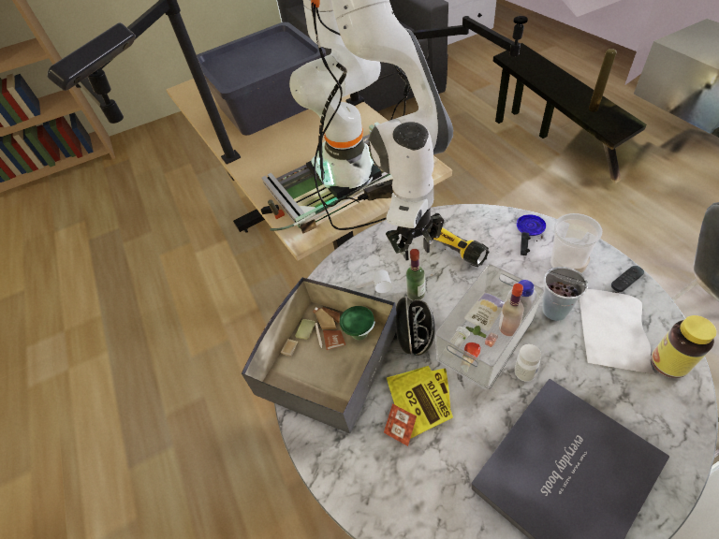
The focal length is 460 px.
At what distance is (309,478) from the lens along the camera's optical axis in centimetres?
101.2

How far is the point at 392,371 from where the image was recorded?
3.784ft

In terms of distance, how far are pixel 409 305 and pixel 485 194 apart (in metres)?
1.50

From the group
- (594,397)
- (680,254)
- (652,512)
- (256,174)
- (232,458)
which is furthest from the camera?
(680,254)

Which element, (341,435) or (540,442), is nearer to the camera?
(540,442)

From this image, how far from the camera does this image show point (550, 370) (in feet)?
3.63

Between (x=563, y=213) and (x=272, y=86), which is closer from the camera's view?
(x=272, y=86)

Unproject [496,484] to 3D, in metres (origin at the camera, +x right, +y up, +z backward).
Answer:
(0.277, -0.434, -0.931)

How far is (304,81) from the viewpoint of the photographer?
45.78 inches

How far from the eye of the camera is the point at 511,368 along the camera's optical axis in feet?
3.68

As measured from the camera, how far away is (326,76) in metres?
1.17

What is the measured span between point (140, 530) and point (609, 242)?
235.7 cm

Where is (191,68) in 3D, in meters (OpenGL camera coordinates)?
(-0.515, 0.615, -1.410)

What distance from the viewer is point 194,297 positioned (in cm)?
231.9

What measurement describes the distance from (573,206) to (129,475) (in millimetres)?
2410

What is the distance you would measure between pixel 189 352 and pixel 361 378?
134.6 centimetres

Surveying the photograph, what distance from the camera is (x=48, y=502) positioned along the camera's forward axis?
175.0cm
